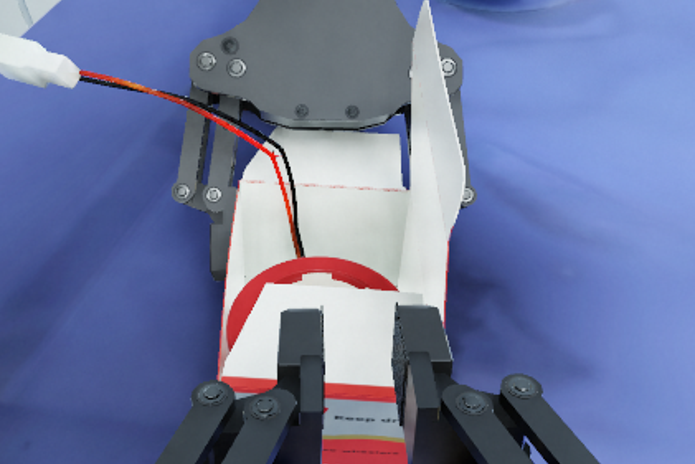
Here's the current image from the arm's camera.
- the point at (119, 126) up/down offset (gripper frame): down by 5 cm
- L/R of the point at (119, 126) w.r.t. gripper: left
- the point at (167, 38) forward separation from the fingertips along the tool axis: 26 cm
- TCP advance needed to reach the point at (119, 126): 19 cm
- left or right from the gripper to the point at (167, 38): left
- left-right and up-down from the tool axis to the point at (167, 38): left by 8 cm; down by 3 cm
